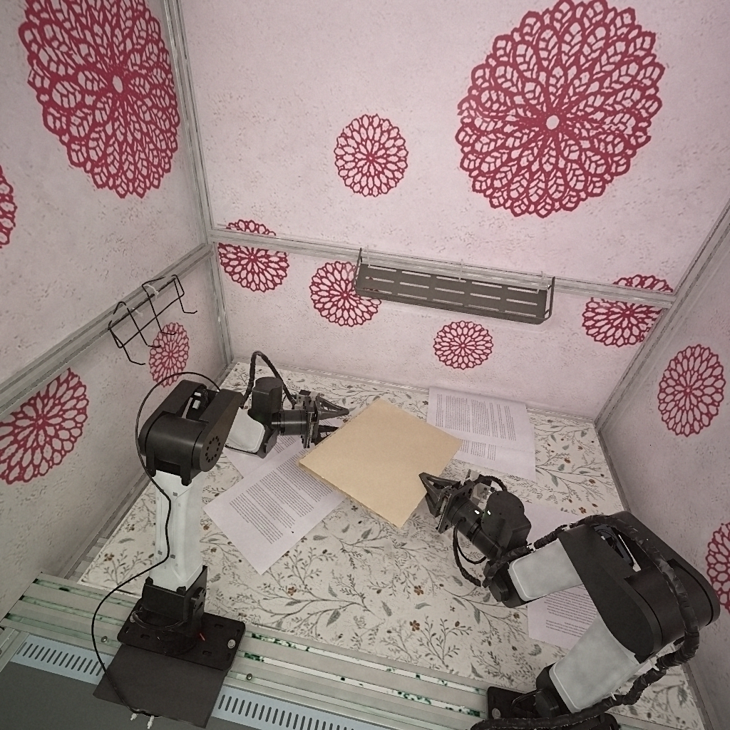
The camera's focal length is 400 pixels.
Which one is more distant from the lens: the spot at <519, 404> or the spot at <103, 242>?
spot at <519, 404>
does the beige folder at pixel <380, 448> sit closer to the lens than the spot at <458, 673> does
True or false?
false
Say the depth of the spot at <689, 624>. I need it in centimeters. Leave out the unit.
35.1
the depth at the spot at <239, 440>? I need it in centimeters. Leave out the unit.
69.2
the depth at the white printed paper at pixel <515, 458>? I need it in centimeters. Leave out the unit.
106.5
